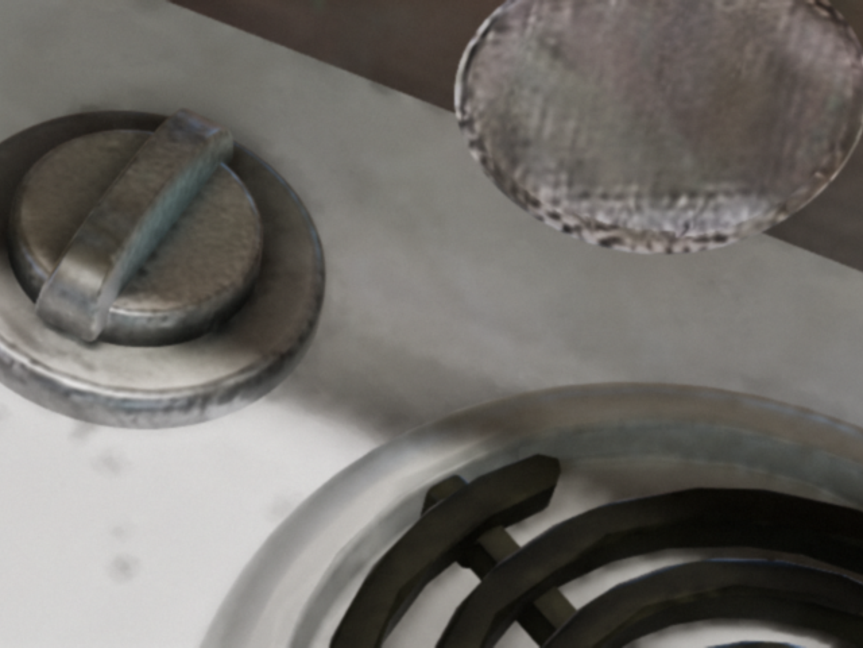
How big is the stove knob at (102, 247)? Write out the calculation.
Actual size ≈ 3.5 cm
Opposite edges: (13, 272), (255, 205)
Size in the image = √((255 − 13)² + (272 − 205)²) = 251 px
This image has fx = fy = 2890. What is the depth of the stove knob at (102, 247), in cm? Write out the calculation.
Distance from the camera = focal length × actual size / size in the image = 2890 × 3.5 / 251 = 40.3 cm
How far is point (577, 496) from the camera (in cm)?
38.1
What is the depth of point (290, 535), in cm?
36.5
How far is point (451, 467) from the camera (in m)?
0.375
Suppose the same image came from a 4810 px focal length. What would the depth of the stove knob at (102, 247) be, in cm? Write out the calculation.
Distance from the camera = focal length × actual size / size in the image = 4810 × 3.5 / 251 = 67.1 cm
